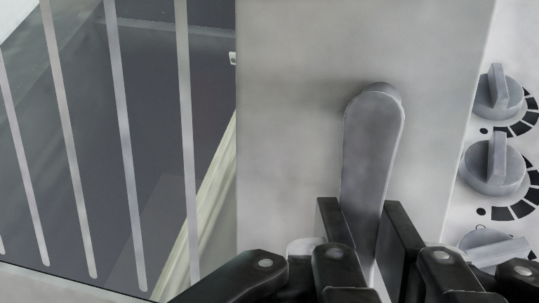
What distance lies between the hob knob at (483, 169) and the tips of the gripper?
approximately 190 mm
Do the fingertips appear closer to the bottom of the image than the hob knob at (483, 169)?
yes
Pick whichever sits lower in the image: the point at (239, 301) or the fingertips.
the point at (239, 301)
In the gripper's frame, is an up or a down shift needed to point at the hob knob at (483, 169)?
down
